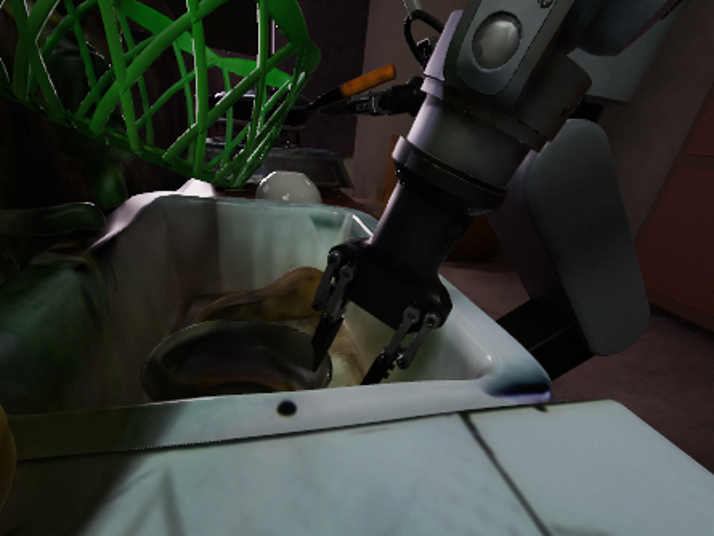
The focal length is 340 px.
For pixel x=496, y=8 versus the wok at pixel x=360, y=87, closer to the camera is pixel x=496, y=8.
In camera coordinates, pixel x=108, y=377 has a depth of 27.0 cm.
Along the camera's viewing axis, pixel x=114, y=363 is 28.6 cm out.
